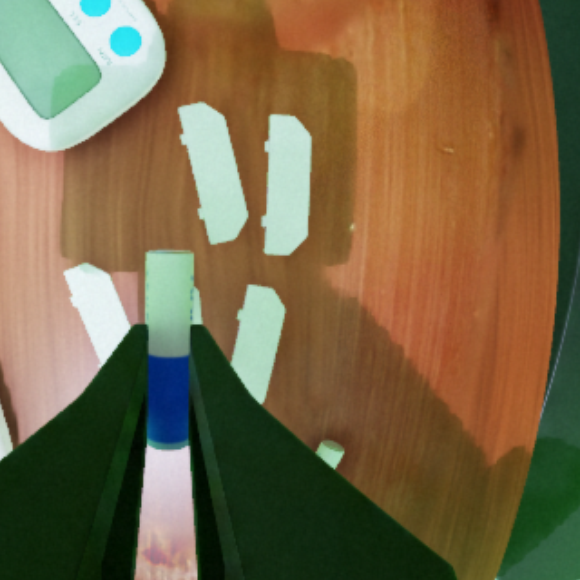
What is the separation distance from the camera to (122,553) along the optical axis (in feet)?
0.26

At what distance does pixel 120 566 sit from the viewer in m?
0.08

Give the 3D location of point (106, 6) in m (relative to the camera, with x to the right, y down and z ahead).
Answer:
(-0.059, -0.094, 0.140)

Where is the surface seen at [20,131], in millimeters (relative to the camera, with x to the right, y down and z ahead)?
(-89, -51, 143)

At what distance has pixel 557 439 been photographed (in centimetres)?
33.7

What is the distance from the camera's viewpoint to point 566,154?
0.33m

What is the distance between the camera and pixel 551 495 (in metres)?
0.35

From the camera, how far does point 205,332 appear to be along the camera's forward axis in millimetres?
99

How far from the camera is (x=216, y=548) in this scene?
8.4 centimetres

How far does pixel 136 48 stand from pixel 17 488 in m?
0.14

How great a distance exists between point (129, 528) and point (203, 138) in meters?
0.14

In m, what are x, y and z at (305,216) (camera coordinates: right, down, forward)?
(0.006, -0.027, 0.187)

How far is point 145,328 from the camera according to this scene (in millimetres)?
98

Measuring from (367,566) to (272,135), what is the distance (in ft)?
0.53

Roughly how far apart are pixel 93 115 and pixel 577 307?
327 millimetres

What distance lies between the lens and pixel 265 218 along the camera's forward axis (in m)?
0.18

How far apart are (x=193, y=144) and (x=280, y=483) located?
0.14 metres
